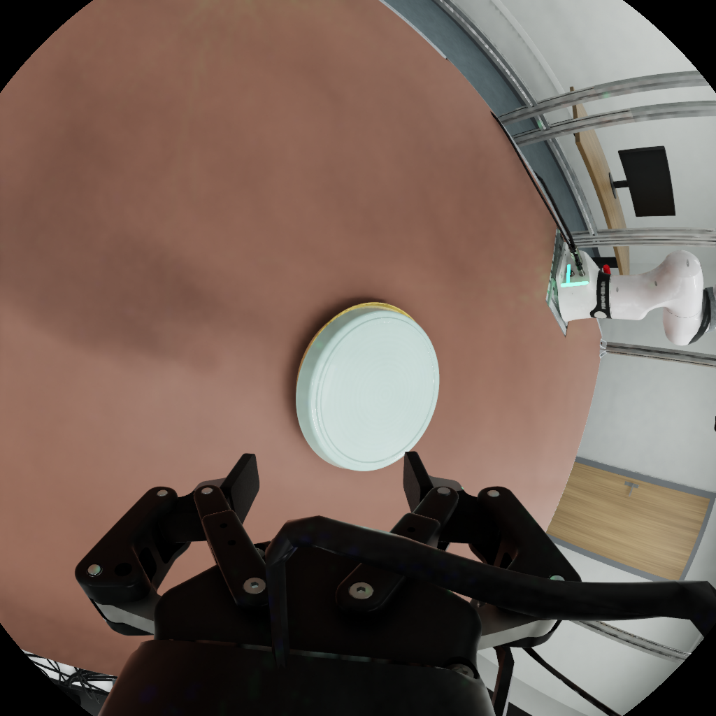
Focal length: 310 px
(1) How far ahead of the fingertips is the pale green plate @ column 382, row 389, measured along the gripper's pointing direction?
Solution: 156 mm.
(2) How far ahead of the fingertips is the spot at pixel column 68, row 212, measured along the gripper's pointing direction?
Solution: 31 mm.
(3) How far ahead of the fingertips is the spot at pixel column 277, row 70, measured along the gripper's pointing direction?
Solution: 132 mm.
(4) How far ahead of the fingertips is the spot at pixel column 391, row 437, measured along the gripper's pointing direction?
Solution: 164 mm.
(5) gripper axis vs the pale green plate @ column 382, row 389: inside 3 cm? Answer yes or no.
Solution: no
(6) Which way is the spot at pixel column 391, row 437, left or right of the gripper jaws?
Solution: Right, I think.
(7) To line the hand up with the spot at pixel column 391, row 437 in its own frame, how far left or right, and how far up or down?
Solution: The gripper should go 57 mm right and 55 mm down.
